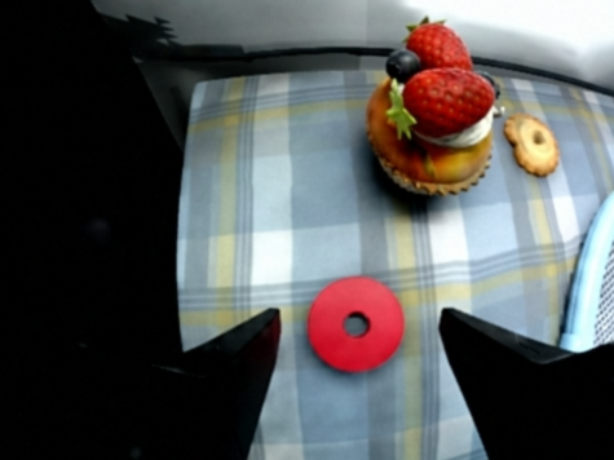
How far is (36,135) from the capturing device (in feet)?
1.006

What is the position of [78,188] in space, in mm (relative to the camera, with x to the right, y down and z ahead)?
(-423, -72, 423)

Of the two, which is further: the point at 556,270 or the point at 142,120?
the point at 142,120

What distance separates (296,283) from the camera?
0.455 feet

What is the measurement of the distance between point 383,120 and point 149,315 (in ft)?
2.189

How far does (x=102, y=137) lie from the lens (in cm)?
49.7

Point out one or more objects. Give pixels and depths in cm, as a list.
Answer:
- blue racket (590, 292): 10.4 cm
- red disc (330, 321): 12.6 cm
- strawberry cupcake (431, 129): 8.7 cm
- small tan cookie (517, 128): 14.0 cm

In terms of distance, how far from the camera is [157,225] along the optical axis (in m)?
0.709

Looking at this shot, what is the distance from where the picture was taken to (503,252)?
132 millimetres

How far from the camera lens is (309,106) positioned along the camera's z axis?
0.524 ft

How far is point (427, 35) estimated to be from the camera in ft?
0.289

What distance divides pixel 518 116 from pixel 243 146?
17.2 centimetres

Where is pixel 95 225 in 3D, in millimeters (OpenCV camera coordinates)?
(-405, -6, 460)

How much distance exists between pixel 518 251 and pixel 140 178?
76.5 cm

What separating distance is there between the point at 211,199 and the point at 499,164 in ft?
0.544

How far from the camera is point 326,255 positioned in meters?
0.141

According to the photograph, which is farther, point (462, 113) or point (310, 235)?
point (310, 235)

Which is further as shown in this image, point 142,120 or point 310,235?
point 142,120
